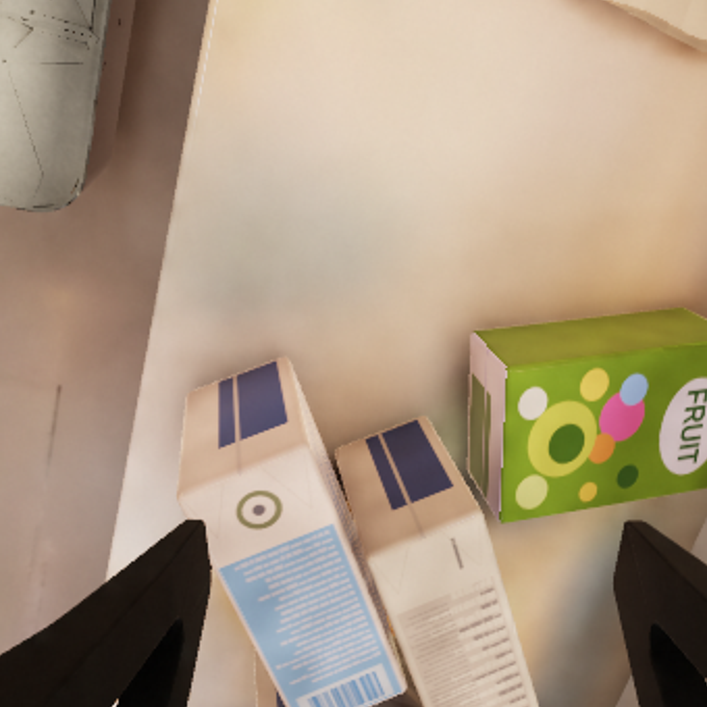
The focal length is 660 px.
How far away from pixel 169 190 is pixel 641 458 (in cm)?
84.4

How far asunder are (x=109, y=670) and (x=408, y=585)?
14.7cm

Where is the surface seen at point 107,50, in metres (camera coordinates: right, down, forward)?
(-0.253, -0.314, 0.666)

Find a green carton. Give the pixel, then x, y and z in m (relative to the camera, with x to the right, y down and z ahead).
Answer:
(612, 381), at (0.090, 0.008, 0.231)

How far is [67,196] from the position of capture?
70.2 centimetres

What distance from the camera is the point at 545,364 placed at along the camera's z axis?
0.734ft

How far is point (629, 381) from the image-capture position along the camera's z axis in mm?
232

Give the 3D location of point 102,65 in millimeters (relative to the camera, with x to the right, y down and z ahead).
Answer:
(-254, -296, 659)

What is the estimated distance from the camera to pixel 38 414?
1.057 metres

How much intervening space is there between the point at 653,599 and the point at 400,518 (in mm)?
127

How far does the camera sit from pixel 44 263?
3.158ft

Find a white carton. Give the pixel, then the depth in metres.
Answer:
(396, 498), 0.225 metres

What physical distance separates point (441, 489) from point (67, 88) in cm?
62.5

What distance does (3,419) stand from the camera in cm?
104.9

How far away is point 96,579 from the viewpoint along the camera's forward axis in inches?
47.32

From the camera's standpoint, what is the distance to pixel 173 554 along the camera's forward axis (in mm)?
97
